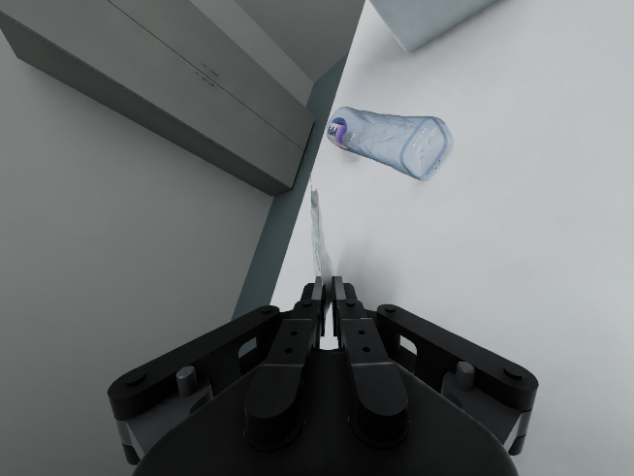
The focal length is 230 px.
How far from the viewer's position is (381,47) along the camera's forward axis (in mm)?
457

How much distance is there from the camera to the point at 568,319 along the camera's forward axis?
0.422ft

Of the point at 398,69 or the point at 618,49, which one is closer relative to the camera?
the point at 618,49

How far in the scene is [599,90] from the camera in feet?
0.525

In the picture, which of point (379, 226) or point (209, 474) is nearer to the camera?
point (209, 474)

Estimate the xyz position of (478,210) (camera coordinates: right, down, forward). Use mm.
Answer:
(150, -24, 196)

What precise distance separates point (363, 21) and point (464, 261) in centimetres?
67.8

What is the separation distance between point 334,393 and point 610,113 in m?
0.263

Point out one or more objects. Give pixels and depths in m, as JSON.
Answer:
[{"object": "clear plastic bottle", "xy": [404, 139], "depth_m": 0.232}, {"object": "crumpled plastic wrapper", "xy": [325, 266], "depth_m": 0.141}]

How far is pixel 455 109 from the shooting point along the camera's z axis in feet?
0.853

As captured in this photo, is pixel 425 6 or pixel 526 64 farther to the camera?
pixel 425 6

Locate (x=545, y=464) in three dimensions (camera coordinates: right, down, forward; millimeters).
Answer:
(133, 131, 115)

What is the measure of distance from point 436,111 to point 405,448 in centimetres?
33.9

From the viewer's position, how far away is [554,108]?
179mm

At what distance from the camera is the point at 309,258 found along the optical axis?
1.229 feet

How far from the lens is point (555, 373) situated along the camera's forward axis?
0.124m

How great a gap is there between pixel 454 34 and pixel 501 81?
14.3 cm

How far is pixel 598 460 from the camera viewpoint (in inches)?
4.02
